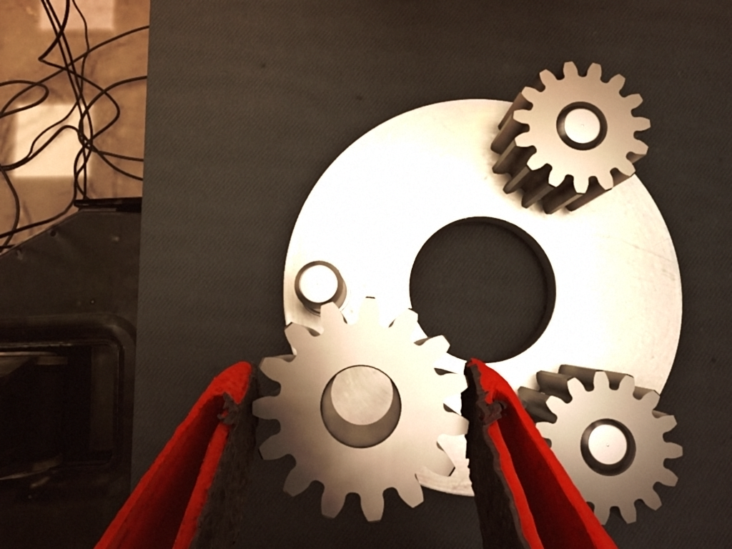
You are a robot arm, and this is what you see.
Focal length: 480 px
What is the true 3D distance from the metal gear near <308, 408> to the spot at pixel <238, 53>? Roughly is fine. Say it as you would aloud.
fifteen centimetres
is the metal gear near <308, 408> further away than 4 centimetres from cam
(yes/no)
yes
Which is farther away in this picture, the spot at pixel <143, 101> or the spot at pixel <653, 515>?
the spot at pixel <143, 101>
Which sits further from the lens, the spot at pixel <646, 451> or the spot at pixel <297, 40>?
the spot at pixel <297, 40>
So how far away from us is the spot at pixel <387, 355> in this picture? Roughly is fine. Say it as you would aloud.
nine centimetres
Work out how far the spot at pixel <238, 53> is from the camera's viewpoint. Roughly is fine. Say it as you would aloud.
eighteen centimetres
distance camera the spot at pixel <181, 285>
Roughly is fine. Say it as you would aloud.
seventeen centimetres
